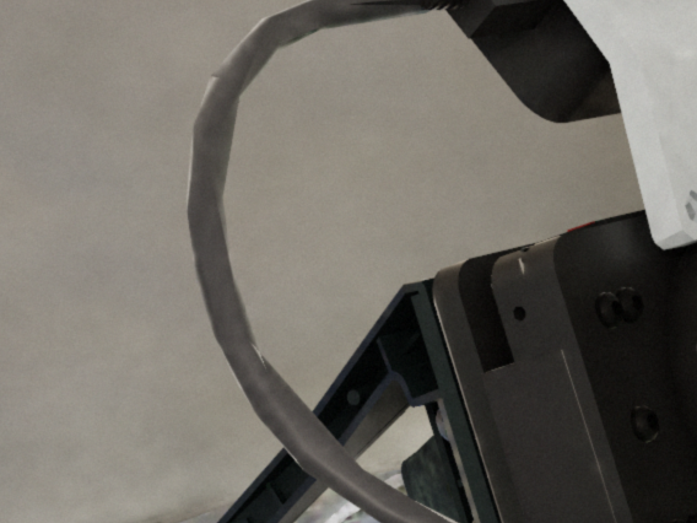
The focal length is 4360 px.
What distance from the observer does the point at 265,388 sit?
61.0 centimetres

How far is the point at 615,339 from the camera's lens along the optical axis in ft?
2.291

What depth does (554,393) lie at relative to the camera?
694mm

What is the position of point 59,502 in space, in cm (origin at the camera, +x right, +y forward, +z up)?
(-8.3, 125.0, -6.9)

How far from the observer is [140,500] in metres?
1.259

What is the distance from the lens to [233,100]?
65.2cm

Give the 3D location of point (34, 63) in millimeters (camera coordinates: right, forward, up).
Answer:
(-73, 1022, 46)

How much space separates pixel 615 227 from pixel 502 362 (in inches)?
1.12

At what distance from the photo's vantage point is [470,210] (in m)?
1.132

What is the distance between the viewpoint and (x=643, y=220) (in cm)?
71.4

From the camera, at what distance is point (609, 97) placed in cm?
74.5

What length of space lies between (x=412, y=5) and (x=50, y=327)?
0.451m

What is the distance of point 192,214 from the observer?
62.9cm

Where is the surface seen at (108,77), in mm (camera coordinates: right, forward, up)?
(-57, 1034, 43)
